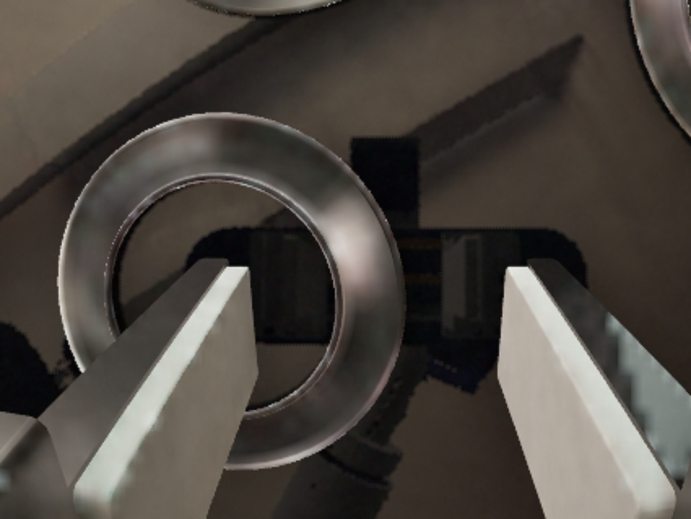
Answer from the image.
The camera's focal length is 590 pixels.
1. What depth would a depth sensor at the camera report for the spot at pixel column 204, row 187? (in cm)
10.3 cm.
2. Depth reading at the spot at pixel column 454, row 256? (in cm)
10.1 cm from the camera.
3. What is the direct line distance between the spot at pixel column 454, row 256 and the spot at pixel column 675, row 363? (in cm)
That's roughly 5.0 cm.
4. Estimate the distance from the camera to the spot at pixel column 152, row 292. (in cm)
I'd say 10.6 cm.
